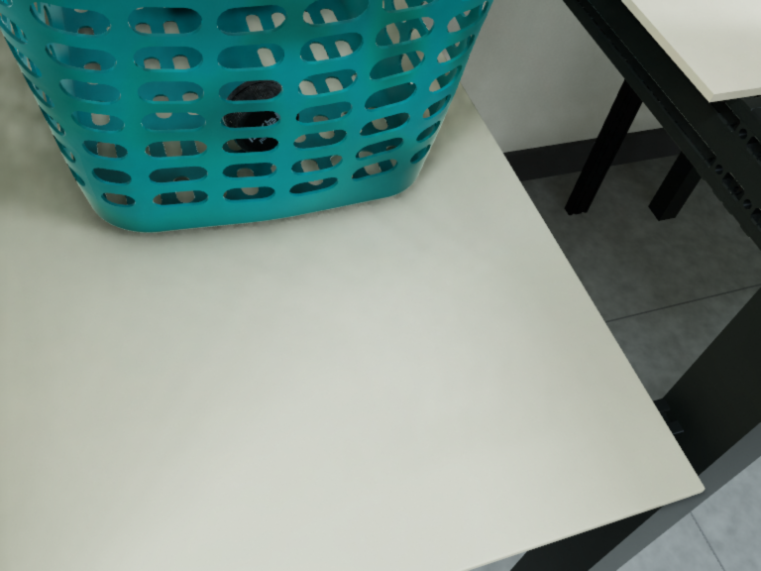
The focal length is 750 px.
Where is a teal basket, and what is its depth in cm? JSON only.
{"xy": [216, 45], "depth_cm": 29.3}
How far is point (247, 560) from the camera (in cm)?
30.6
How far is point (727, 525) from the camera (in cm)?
111.5
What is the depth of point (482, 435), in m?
0.353
